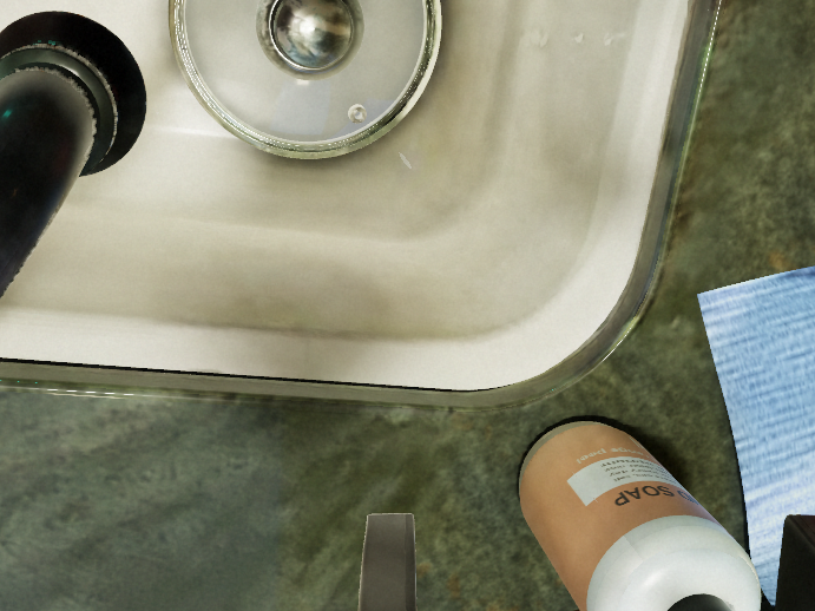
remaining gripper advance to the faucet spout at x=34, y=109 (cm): 3.8
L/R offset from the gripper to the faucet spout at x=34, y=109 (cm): 9.3 to the left
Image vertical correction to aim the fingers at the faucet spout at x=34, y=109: up
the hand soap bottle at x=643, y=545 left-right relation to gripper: right
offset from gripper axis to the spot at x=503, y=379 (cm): 2.5 to the right / 6.7 down
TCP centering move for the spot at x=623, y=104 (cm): 8.1 to the right / 6.1 up
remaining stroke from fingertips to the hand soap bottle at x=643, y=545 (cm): 21.0
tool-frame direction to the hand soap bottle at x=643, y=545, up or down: down
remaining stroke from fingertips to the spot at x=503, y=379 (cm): 34.1
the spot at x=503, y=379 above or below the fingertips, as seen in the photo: above
